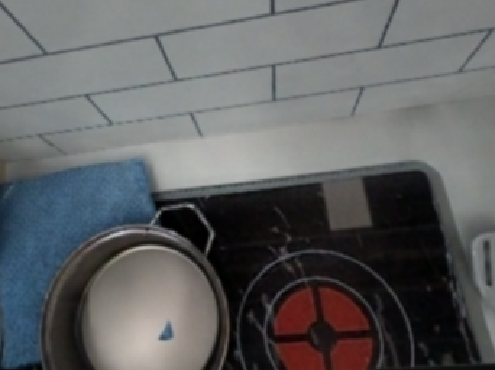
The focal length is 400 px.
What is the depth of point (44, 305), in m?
0.21
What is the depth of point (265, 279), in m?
0.23
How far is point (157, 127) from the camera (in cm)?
25.6
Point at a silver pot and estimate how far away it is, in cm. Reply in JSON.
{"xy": [77, 346], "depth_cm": 22.9}
